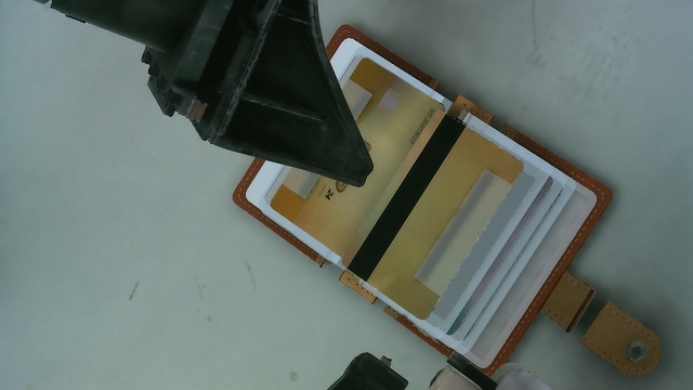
Input: What's the depth to the card holder at <460, 249>, in inches? Format: JSON
Output: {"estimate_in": 35.2}
Input: Depth of pixel <59, 192> from the viewer, in inches? Format: JSON
Output: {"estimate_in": 40.5}
Input: in the picture how much farther away pixel <102, 363> is than pixel <199, 94>
Give it in inches. Format: JSON
Output: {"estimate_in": 6.5}
Input: What's the camera's distance to pixel <530, 374>, in inches? Format: JSON
Output: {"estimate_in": 26.3}
Input: Which of pixel <28, 77> or pixel <656, 241> is the shorter distance from the camera? Format: JSON
Output: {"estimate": "pixel <656, 241>"}
Input: What's the distance from my viewpoint to pixel <18, 126>, in inches? Format: JSON
Output: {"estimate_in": 41.4}
Input: How far is pixel <59, 192> located from the card holder at <460, 249>, in inches? Format: JSON
Output: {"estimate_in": 9.6}
